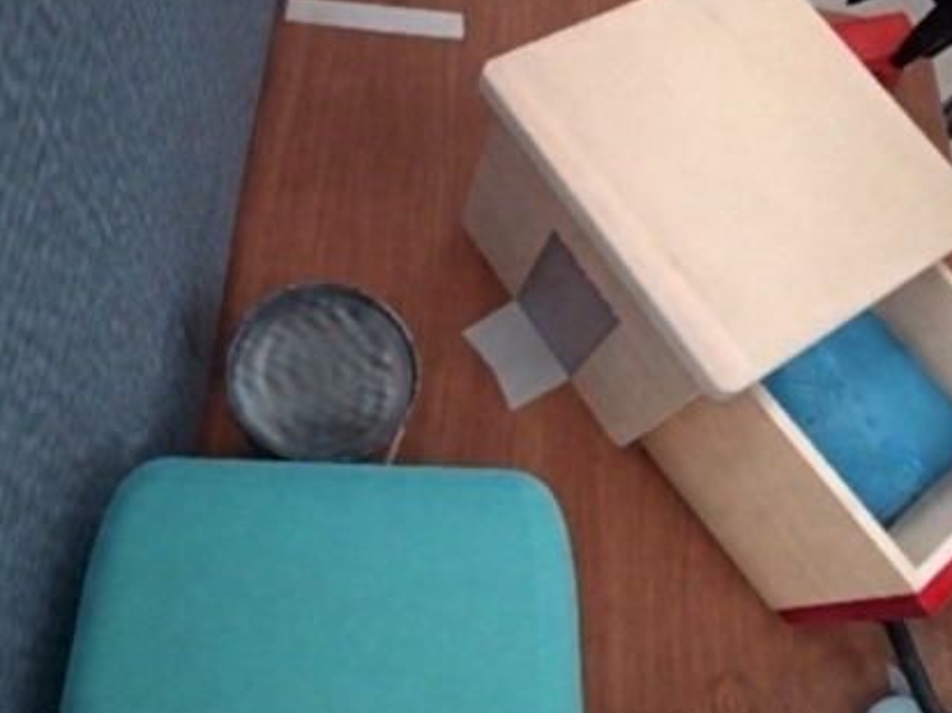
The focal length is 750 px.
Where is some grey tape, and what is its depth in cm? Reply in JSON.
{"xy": [545, 356], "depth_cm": 34.7}
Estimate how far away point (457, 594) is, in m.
0.160
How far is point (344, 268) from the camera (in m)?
0.346
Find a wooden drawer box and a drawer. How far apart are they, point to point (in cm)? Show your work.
Wooden drawer box: at (676, 197), depth ≈ 26.6 cm
Drawer: at (798, 527), depth ≈ 28.1 cm
Gap in the image plane ≈ 13.0 cm
Depth gap = 28.1 - 26.6 = 1.5 cm
Straight-line distance = √(gap in the image plane² + depth gap²) = √(13.0² + 1.5²) = 13.1 cm
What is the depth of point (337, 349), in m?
0.249
